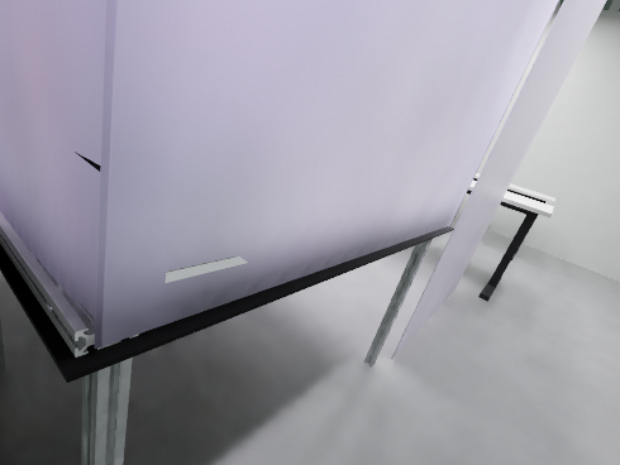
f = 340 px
**Question:** So how far away from us is pixel (224, 61) in this picture, in cm?
**Answer:** Roughly 28.8 centimetres

**Question:** How far is pixel (347, 150) from where the picture was taken, in cm?
**Answer:** Roughly 49.6 centimetres

**Question:** In terms of distance to the camera, which is greater: pixel (130, 234) or pixel (416, 224)?
**Answer:** Pixel (416, 224)

**Question:** Figure out whether pixel (420, 140) or pixel (33, 104) is nearer the camera.
**Answer:** Pixel (33, 104)

**Question:** please estimate depth for pixel (147, 322)
Answer in cm.
**Answer:** Roughly 33.8 centimetres

**Question:** Now find how far pixel (33, 104) is from pixel (130, 234). Answer in cm.
**Answer:** Roughly 16.9 centimetres

